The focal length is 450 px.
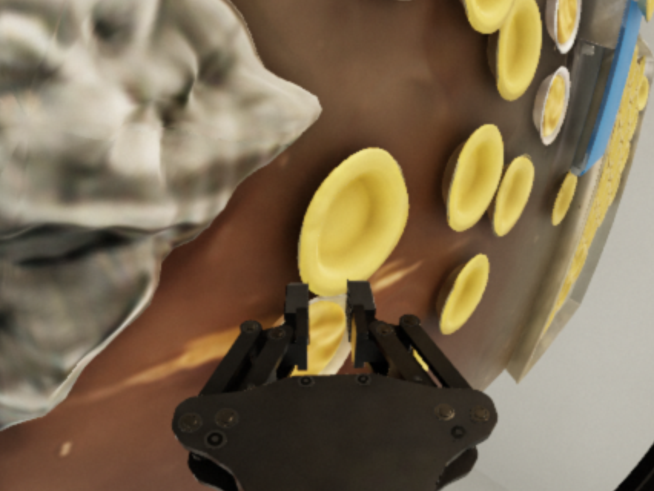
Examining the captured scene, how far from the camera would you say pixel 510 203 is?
0.39 meters

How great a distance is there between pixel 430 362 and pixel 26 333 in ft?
0.38

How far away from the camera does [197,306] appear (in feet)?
0.61

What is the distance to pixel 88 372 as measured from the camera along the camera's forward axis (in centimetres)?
15.9

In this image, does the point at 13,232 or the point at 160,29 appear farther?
the point at 160,29

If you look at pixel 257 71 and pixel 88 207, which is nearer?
pixel 88 207

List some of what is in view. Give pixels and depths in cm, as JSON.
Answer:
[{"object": "pastry shell", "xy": [370, 195], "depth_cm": 23.4}, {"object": "filled tart mold", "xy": [565, 29], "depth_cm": 32.3}]

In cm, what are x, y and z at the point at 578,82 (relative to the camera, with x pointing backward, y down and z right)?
(-43.8, -18.1, 29.0)

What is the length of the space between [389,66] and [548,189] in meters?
0.37

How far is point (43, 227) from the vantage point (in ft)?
0.32

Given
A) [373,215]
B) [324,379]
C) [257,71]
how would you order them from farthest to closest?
[373,215] → [257,71] → [324,379]

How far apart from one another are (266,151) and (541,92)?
0.31 meters

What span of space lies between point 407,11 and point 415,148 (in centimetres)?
7.9

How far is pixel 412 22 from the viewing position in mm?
205

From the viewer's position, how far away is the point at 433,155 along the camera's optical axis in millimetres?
269

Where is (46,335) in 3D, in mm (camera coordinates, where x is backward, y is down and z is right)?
(-98, 24, -71)

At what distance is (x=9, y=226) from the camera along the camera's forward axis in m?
0.08

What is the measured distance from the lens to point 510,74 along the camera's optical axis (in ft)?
0.95
